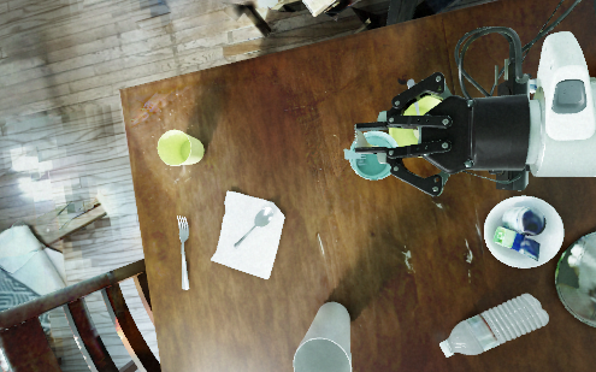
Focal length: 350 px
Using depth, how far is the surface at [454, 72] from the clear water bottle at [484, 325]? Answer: 498 mm
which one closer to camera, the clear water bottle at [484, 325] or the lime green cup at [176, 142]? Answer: the clear water bottle
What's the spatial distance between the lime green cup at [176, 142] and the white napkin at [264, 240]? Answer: 299 mm
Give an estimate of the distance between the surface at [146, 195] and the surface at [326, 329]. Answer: 528 mm
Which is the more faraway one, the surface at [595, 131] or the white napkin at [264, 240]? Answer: the white napkin at [264, 240]
